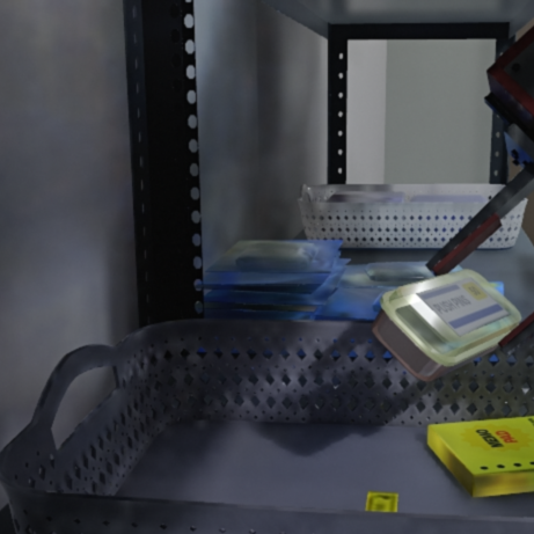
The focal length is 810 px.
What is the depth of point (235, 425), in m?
0.560
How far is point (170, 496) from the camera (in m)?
0.460
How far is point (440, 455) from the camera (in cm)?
50.5
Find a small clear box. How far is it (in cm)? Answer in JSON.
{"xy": [430, 311], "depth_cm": 36.8}
